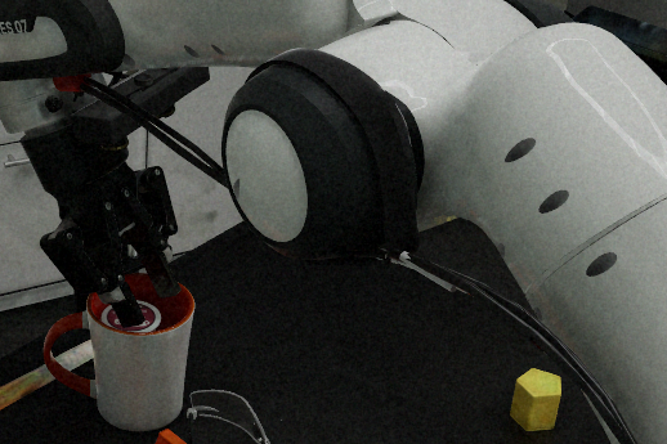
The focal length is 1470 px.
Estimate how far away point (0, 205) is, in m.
2.669
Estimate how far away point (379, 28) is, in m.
0.750
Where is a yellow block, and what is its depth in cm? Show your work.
Location: (537, 390)
Opposite edges: (530, 430), (541, 370)
Span in the image = √((541 - 530)² + (430 - 370)²) = 61 px
Physical span ≈ 5.4 cm
Depth = focal length × physical span / span in the image = 1470 × 5.4 / 61 = 130.1 cm
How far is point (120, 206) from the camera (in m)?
1.189
